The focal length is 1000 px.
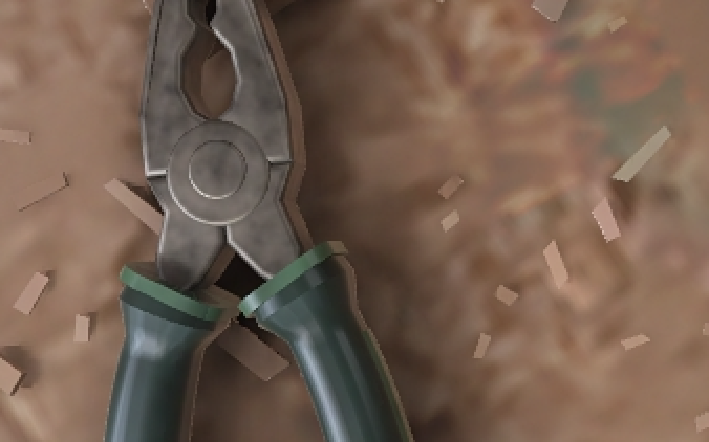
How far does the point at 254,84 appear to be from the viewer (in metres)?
0.17

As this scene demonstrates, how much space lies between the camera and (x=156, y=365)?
166mm

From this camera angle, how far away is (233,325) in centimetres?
18.0

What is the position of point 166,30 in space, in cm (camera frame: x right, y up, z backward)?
(-3.1, 3.1, -16.9)

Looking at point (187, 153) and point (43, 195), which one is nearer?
point (187, 153)

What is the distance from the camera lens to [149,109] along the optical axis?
6.64 inches

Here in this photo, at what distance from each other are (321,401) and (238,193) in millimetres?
36

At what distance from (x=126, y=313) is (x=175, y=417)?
0.75 inches

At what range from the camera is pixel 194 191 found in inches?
6.57

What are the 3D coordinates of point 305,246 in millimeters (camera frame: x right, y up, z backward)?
(-8, -4, -166)

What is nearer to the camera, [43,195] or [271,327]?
[271,327]

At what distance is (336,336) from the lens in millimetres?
161

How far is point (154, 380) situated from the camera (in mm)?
166

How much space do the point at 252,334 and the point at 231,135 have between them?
37 mm

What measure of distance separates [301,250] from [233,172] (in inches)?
0.65

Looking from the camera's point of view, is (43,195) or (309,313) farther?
(43,195)

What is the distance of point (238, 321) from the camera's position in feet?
0.59

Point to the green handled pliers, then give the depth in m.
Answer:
[225,162], 0.166 m
